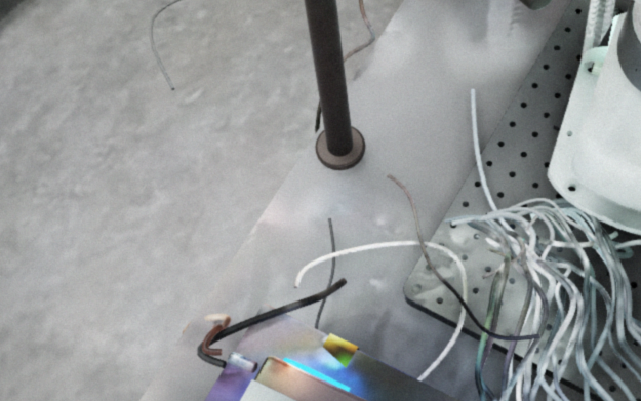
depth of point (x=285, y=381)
3.4 ft
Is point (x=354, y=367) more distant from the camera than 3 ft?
yes
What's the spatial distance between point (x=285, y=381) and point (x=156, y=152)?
4.4 ft
